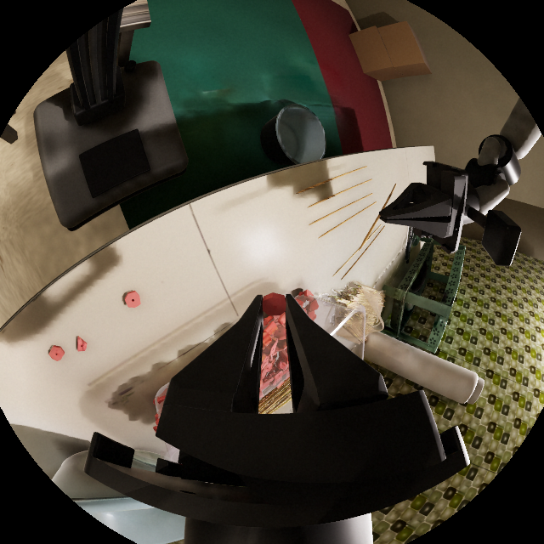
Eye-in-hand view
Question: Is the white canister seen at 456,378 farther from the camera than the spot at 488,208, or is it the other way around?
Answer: white canister seen at 456,378

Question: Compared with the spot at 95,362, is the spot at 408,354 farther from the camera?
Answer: yes

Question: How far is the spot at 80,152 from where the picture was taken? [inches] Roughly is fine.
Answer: 14

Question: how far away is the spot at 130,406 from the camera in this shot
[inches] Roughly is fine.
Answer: 7

